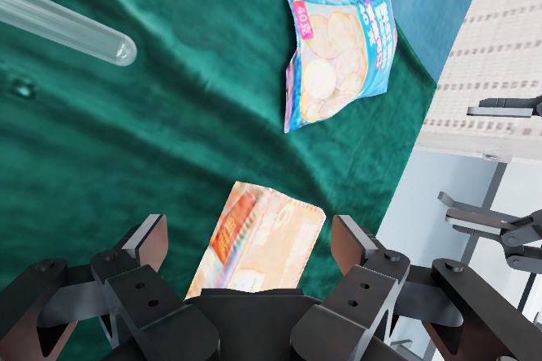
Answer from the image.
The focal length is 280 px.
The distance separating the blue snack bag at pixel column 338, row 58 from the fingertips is 0.183 m.
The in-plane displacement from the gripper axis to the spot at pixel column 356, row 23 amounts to 0.101 m to the right and 0.135 m up.
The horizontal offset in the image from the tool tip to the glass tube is 0.108 m to the left.
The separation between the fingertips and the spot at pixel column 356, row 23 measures 0.227 m.
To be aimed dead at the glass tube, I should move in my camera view up.
